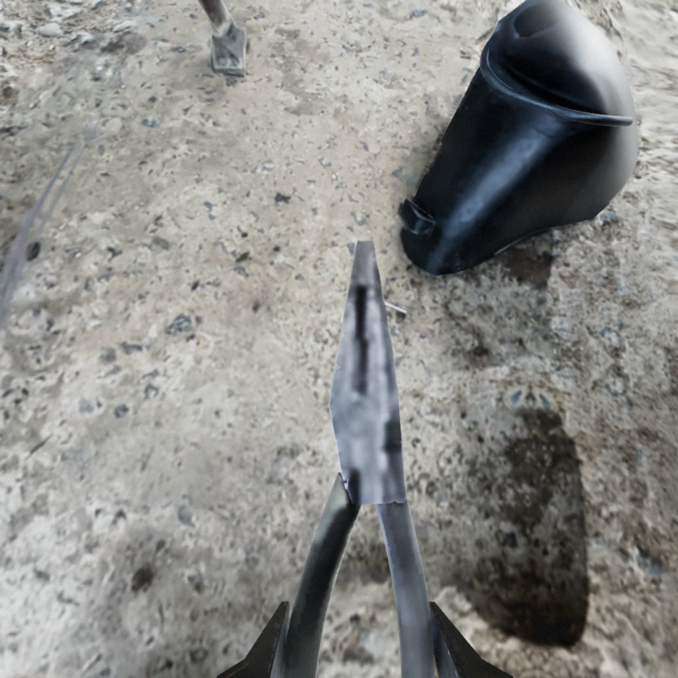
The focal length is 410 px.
The straight-line distance between the gripper tips and the black plastic cover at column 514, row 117 is 31.1 centimeters.
